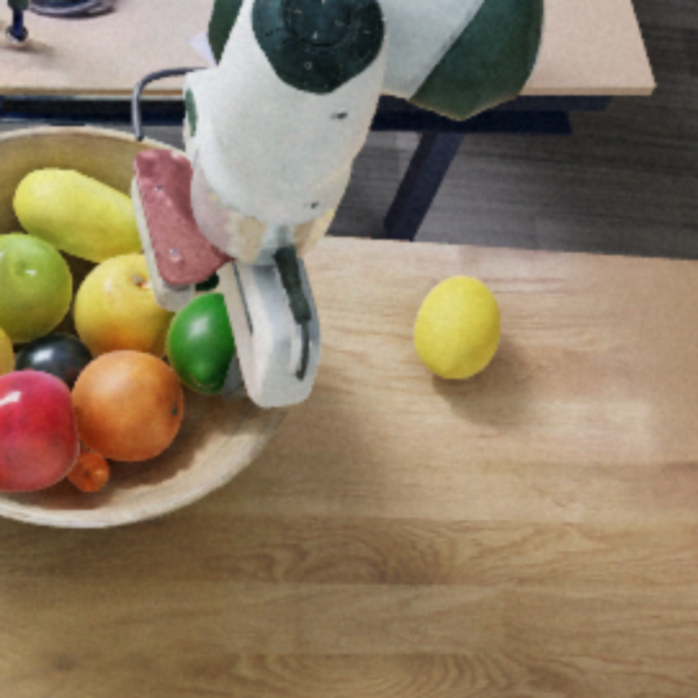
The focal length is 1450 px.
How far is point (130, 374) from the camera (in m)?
0.981
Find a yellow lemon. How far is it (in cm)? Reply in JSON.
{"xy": [457, 341], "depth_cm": 111.2}
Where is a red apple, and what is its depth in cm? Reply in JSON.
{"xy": [14, 441], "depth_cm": 92.3}
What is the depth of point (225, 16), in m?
0.784
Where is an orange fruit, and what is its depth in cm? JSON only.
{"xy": [109, 392], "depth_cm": 97.4}
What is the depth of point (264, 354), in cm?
84.5
